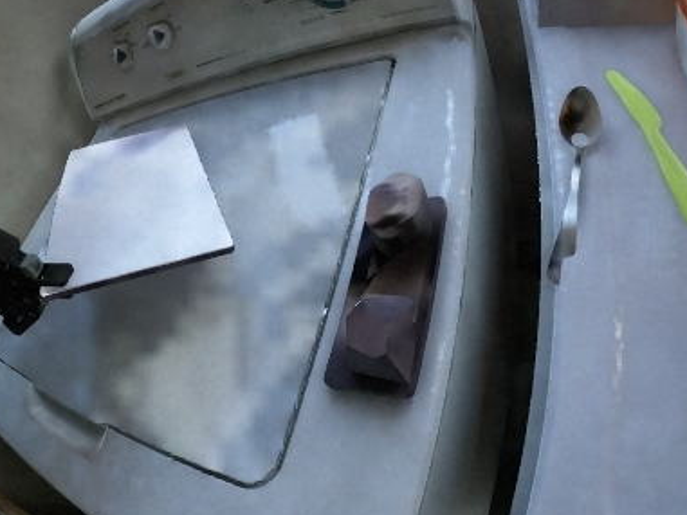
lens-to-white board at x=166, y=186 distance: 14.9 inches
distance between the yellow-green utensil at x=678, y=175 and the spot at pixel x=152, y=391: 16.9 inches
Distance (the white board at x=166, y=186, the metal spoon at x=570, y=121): 14.1 inches
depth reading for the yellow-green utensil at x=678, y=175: 9.4 inches
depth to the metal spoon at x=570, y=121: 11.7 inches
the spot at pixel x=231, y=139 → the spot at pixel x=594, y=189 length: 14.6 inches
